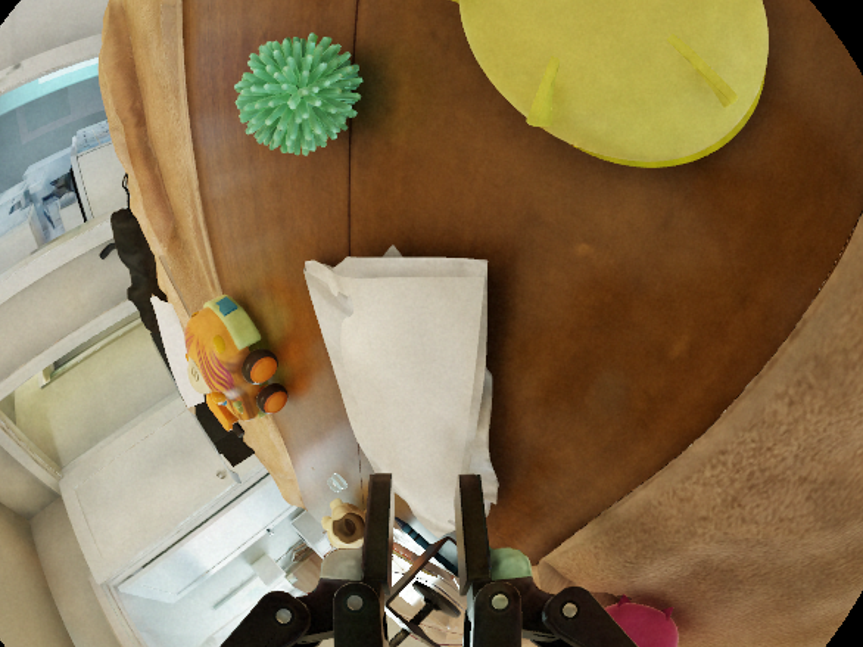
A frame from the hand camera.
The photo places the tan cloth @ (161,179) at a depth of 0.28 meters.
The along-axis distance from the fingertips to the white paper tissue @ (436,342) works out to 0.03 meters.
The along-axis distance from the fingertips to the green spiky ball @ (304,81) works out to 0.04 meters.
